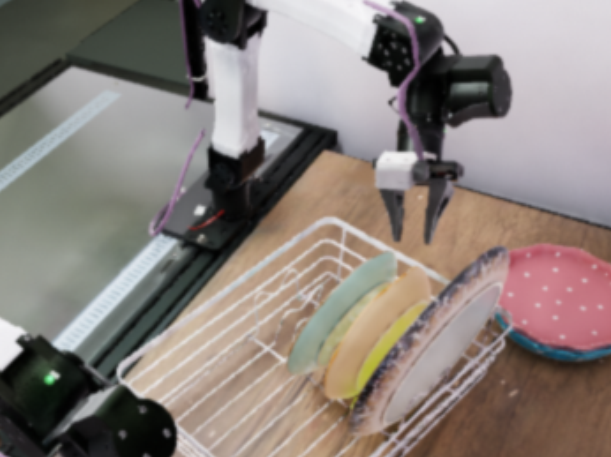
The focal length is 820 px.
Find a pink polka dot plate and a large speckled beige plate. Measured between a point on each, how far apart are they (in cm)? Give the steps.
Pink polka dot plate: at (603, 306), depth ≈ 112.8 cm
Large speckled beige plate: at (465, 295), depth ≈ 83.6 cm
Difference across the image ≈ 28.5 cm
Depth difference = 112.8 - 83.6 = 29.2 cm
Total distance = √(difference across the image² + depth difference²) = √(28.5² + 29.2²) = 40.8 cm
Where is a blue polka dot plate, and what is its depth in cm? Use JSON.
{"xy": [551, 353], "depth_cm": 108.0}
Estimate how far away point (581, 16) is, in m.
1.18
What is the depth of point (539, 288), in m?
1.16
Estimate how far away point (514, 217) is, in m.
1.31
